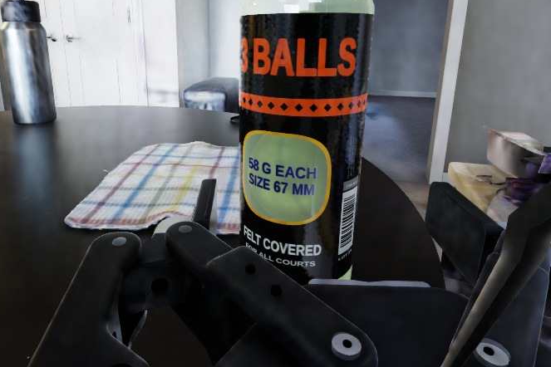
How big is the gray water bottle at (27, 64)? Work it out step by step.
Real size ≈ 21.1 cm
Opposite edges: (21, 21), (36, 124)
Size in the image = √((36 − 21)² + (124 − 21)²) = 104 px
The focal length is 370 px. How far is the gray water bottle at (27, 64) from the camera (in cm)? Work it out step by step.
Distance from the camera = focal length × real size / size in the image = 370 × 21.1 / 104 = 75.1 cm
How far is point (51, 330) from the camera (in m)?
0.075
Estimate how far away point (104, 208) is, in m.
0.405
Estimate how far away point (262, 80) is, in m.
0.195
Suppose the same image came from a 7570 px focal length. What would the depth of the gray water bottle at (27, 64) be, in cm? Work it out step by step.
Distance from the camera = focal length × real size / size in the image = 7570 × 21.1 / 104 = 1535.8 cm
